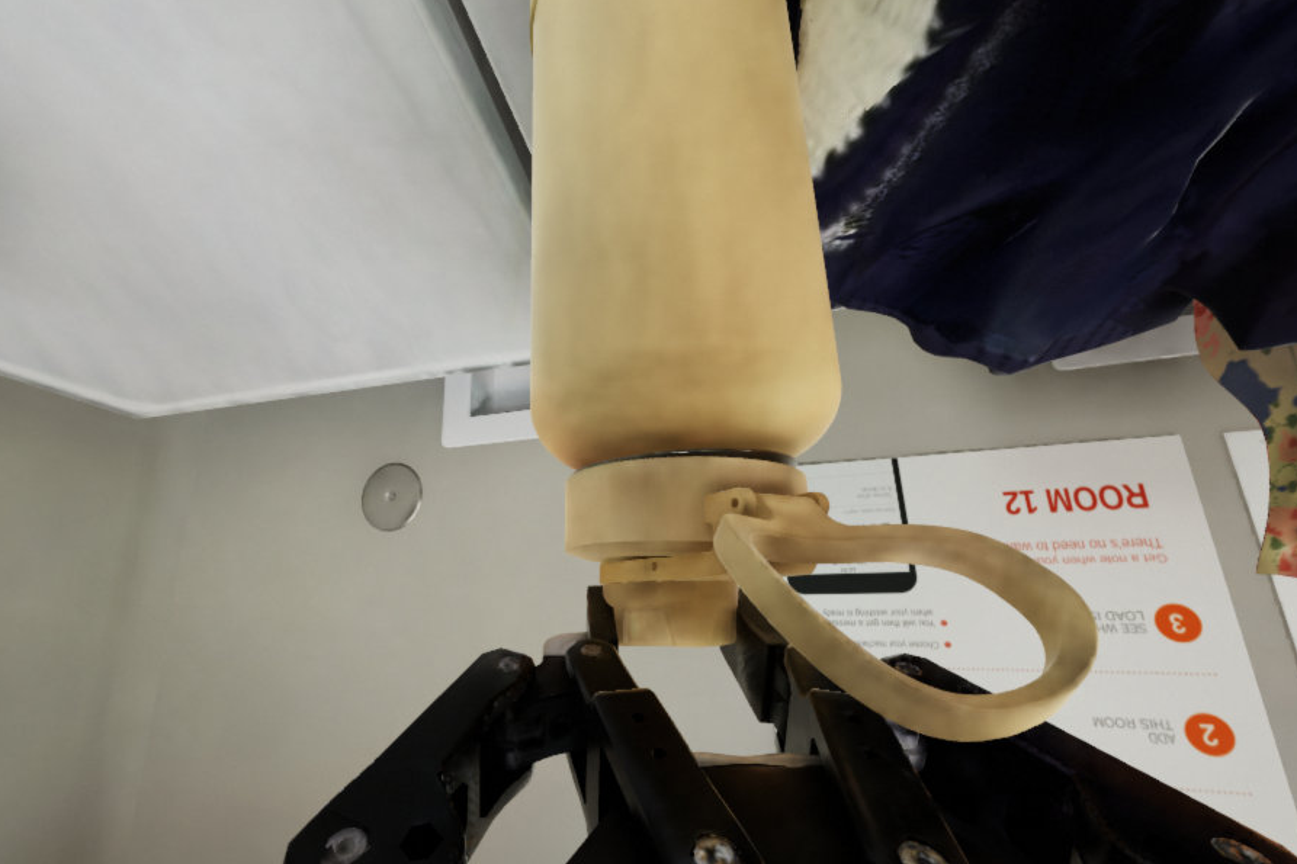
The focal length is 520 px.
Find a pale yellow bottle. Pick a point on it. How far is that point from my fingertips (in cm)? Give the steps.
Where the fingertips would meet: at (664, 616), depth ≈ 16.7 cm
Pale yellow bottle: at (641, 83), depth ≈ 13.8 cm
Forward = object depth − fingertip depth = 13.8 − 16.7 = -2.9 cm
Right of the fingertips ≈ -1.1 cm
Down from the fingertips ≈ -14.8 cm
Straight-line distance = √(forward² + right² + down²) = √((-2.9)² + (-1.1)² + (-14.8)²) = 15.1 cm
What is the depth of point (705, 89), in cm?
13.5
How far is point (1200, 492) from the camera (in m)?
0.504
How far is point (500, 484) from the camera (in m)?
0.738
